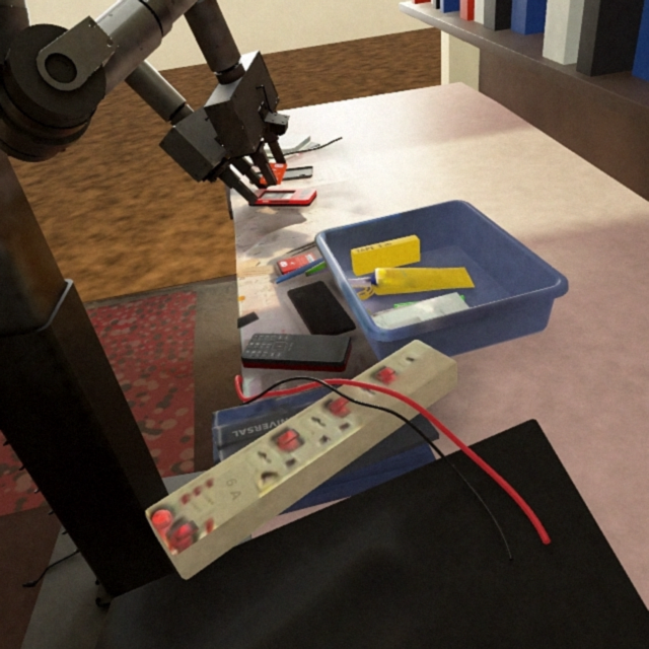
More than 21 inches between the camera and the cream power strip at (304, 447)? no
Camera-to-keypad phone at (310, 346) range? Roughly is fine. 23 inches
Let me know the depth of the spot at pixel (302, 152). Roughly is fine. 46 inches
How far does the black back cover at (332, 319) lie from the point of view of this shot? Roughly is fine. 25 inches
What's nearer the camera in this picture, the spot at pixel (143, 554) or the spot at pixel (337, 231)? the spot at pixel (337, 231)
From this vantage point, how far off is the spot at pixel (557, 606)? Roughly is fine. 13 inches
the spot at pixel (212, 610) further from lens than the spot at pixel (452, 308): no
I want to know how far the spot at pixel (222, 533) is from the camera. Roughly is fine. 15 inches
